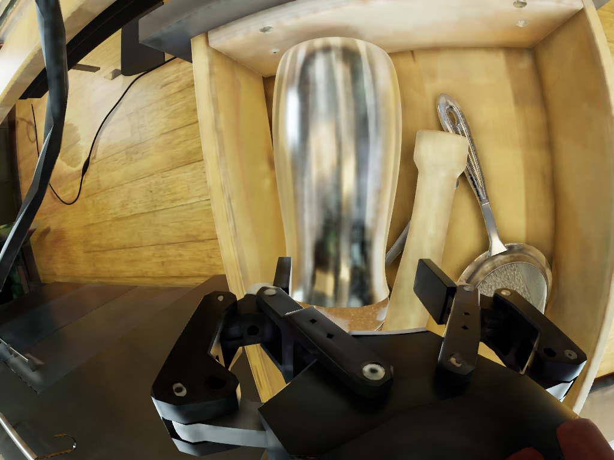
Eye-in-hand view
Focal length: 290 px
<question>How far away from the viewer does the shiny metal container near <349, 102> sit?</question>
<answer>14.3 centimeters</answer>
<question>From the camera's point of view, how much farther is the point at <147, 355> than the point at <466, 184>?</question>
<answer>23.2 centimeters</answer>
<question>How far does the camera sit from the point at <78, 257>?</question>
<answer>126.8 centimeters</answer>
